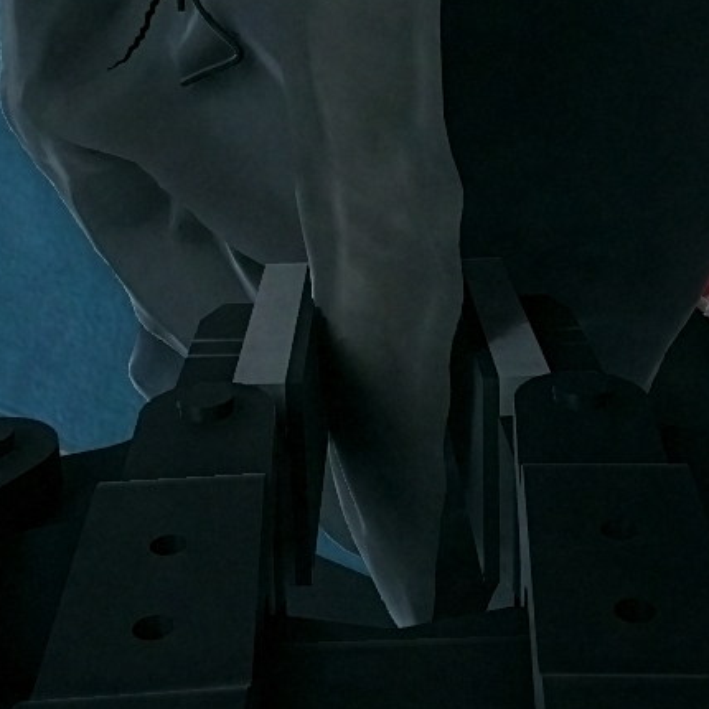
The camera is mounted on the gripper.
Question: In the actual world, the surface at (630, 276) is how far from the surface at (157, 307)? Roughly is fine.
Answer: 20cm.

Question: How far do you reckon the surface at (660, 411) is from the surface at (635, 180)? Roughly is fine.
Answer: 15cm.

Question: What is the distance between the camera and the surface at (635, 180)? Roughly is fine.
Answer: 19cm.

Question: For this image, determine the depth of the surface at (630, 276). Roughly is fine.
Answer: 20cm.

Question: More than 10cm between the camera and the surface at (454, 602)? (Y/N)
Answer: Y.

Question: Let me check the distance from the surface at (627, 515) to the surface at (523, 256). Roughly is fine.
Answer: 10cm.

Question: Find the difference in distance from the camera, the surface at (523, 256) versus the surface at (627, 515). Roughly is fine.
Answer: 9cm.

